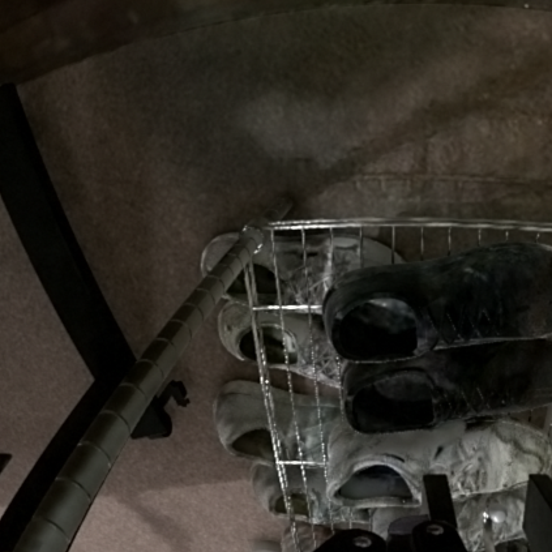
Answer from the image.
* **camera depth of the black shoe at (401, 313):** 49.3 centimetres
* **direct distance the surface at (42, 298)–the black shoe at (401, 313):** 62.4 centimetres
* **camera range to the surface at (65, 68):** 64.8 centimetres
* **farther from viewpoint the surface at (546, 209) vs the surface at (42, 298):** The surface at (42, 298)
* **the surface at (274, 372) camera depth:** 77.5 centimetres
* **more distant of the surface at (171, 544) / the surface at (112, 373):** The surface at (171, 544)
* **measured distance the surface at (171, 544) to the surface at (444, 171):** 99.4 centimetres
